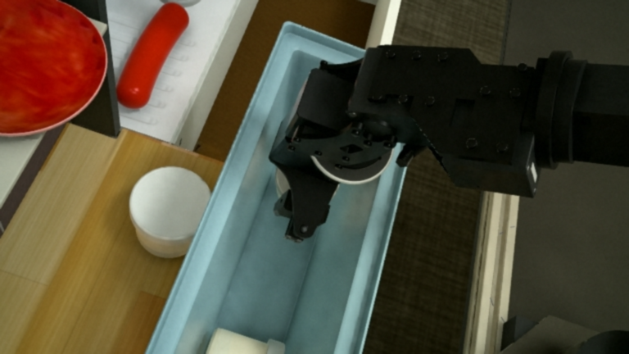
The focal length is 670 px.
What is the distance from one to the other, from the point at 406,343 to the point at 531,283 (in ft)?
2.354

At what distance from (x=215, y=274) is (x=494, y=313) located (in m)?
0.264

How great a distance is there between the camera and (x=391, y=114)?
289mm

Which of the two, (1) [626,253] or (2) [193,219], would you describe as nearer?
(2) [193,219]

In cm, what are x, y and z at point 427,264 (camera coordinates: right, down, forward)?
(23.2, 18.0, 137.5)

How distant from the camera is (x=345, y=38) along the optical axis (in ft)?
2.612

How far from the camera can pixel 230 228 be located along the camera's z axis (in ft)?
1.324

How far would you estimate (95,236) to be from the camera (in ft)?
1.602

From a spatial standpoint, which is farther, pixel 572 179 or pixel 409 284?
pixel 409 284

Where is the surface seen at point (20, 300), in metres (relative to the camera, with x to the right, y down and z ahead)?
(-0.201, 0.084, 0.455)

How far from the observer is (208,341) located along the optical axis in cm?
46.5

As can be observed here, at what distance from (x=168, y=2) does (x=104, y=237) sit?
21.5 centimetres

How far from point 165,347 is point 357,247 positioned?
0.410 feet

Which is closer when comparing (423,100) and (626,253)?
(423,100)

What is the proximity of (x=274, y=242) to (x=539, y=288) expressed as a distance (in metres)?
0.253

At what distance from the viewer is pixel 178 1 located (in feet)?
1.976

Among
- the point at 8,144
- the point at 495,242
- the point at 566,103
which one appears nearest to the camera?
the point at 566,103

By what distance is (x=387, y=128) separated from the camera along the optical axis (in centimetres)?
29.8

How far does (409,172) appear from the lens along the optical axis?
4.839 feet

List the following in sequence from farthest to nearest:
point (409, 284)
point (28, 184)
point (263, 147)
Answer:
point (409, 284)
point (28, 184)
point (263, 147)

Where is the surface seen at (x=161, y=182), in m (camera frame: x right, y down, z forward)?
(-0.108, 0.004, 0.469)

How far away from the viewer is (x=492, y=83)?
0.272 meters
